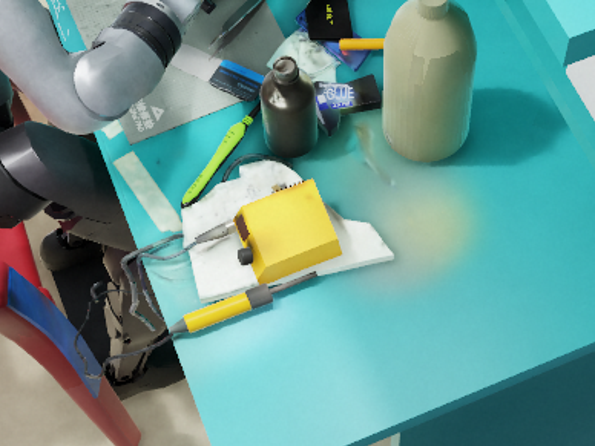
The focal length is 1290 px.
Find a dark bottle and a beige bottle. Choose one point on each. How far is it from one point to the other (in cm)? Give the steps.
Dark bottle: at (276, 100), depth ≈ 131.8 cm
Beige bottle: at (420, 121), depth ≈ 132.9 cm
Difference across the image ≈ 15.0 cm
Depth difference = 132.9 - 131.8 = 1.1 cm
Straight-line distance = √(difference across the image² + depth difference²) = √(15.0² + 1.1²) = 15.0 cm
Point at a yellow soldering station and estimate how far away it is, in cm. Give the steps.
Pixel: (266, 232)
Edges: (251, 202), (282, 277)
Size in pixels = √((282 - 251)² + (277 - 202)²) = 81 px
Actual size ≈ 8.4 cm
Distance = focal length × actual size / size in pixels = 1290 × 8.4 / 81 = 133.8 cm
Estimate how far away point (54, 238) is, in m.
2.077
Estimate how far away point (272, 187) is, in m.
1.355
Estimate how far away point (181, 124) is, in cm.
142.6
